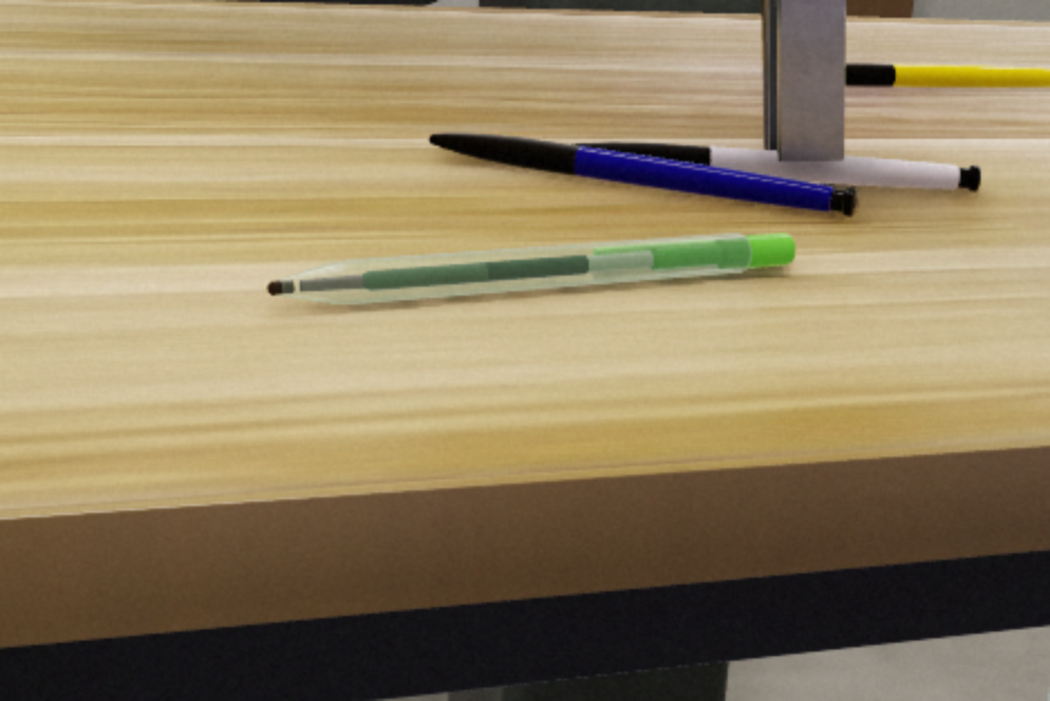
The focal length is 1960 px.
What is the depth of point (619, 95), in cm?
76.8
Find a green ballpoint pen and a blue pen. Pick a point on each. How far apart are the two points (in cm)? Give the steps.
Green ballpoint pen: pixel (722, 249), depth: about 52.4 cm
Blue pen: pixel (538, 148), depth: about 62.6 cm
Difference across the image: about 6.9 cm
Depth difference = 62.6 - 52.4 = 10.2 cm
Distance = sqrt(difference across the image^2 + depth difference^2) = sqrt(6.9^2 + 10.2^2) = 12.3 cm
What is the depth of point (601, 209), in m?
0.589
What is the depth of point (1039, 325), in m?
0.509
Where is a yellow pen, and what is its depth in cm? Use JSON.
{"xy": [907, 75], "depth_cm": 83.4}
